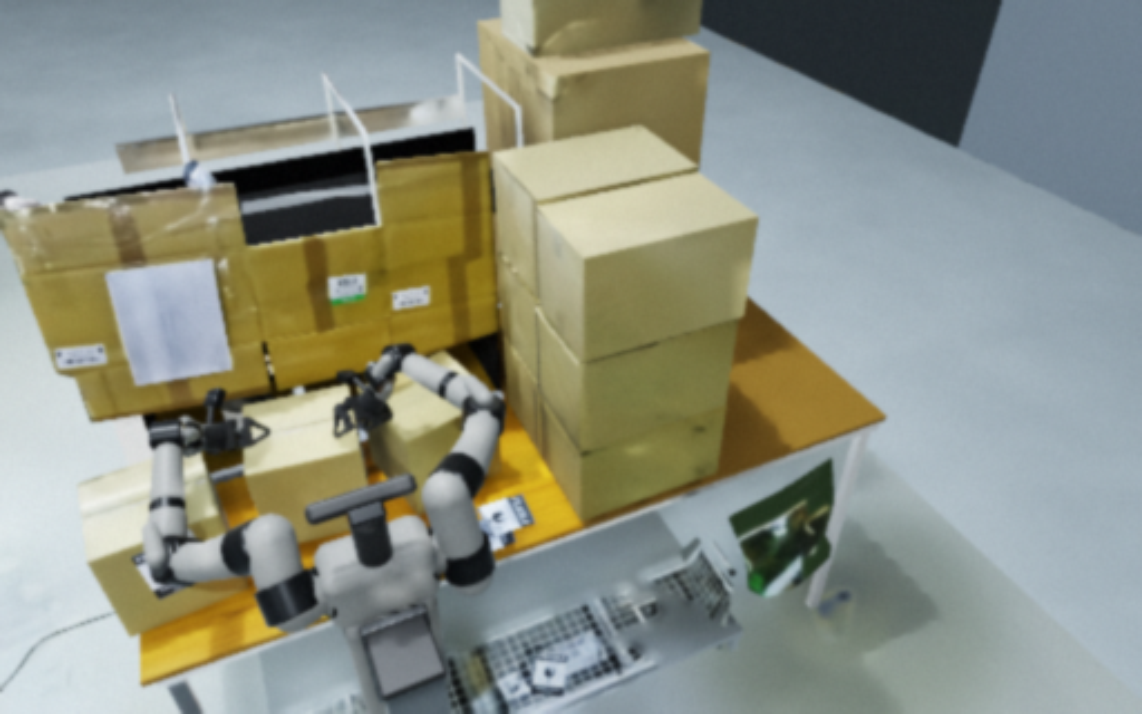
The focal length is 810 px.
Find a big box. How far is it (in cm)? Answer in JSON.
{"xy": [556, 177], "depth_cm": 179.7}
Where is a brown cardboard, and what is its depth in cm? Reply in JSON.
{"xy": [130, 297], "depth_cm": 173.5}
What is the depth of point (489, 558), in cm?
144.7
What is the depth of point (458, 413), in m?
1.953
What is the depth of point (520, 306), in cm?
200.8
